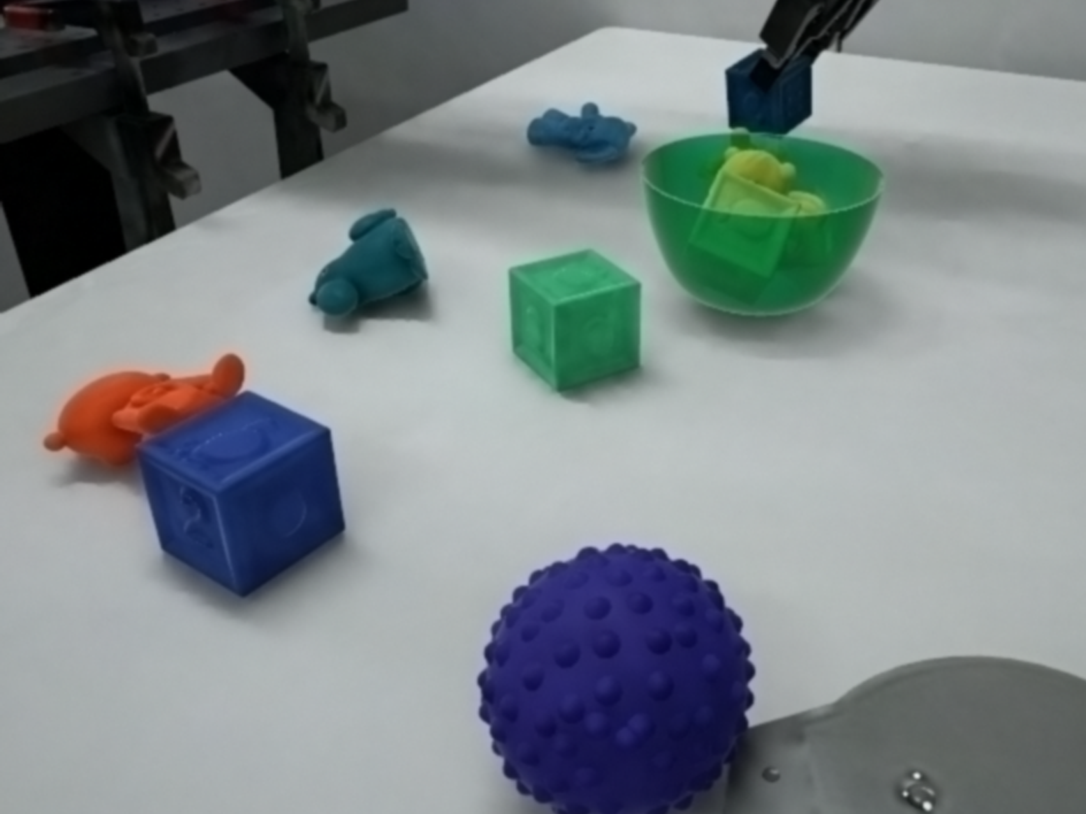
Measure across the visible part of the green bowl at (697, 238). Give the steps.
True size: about 13.2 cm
Edges: (649, 223), (871, 223)
Apparent size = 871 - 649 = 222 px
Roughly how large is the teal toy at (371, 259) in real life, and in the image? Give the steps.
True size: about 6.6 cm
Edges: (316, 278), (417, 244)
Apparent size = sqrt((417 - 316)^2 + (278 - 244)^2) = 107 px
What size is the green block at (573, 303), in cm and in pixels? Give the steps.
True size: about 7.5 cm
Edges: (562, 255), (592, 382)
Apparent size = sqrt((592 - 562)^2 + (382 - 255)^2) = 130 px
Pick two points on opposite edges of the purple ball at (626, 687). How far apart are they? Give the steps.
True size: about 8.1 cm
Edges: (488, 667), (751, 706)
Apparent size = sqrt((751 - 488)^2 + (706 - 667)^2) = 266 px
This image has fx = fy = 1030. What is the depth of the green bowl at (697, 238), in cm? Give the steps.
Depth = focal length * true size / apparent size = 1030 * 13.2 / 222 = 61.2 cm
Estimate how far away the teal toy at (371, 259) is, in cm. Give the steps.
Depth = focal length * true size / apparent size = 1030 * 6.6 / 107 = 63.5 cm
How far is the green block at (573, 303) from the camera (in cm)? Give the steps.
Depth = focal length * true size / apparent size = 1030 * 7.5 / 130 = 59.4 cm
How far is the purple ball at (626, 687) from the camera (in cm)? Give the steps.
Depth = focal length * true size / apparent size = 1030 * 8.1 / 266 = 31.4 cm
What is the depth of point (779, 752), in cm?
33.3
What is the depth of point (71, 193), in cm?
87.2
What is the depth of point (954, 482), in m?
0.500
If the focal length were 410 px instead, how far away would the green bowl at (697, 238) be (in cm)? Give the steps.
Depth = focal length * true size / apparent size = 410 * 13.2 / 222 = 24.4 cm
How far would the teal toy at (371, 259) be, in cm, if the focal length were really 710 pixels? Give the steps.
Depth = focal length * true size / apparent size = 710 * 6.6 / 107 = 43.8 cm
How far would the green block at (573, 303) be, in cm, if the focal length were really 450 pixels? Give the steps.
Depth = focal length * true size / apparent size = 450 * 7.5 / 130 = 26.0 cm
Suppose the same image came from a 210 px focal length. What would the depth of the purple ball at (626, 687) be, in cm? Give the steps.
Depth = focal length * true size / apparent size = 210 * 8.1 / 266 = 6.4 cm
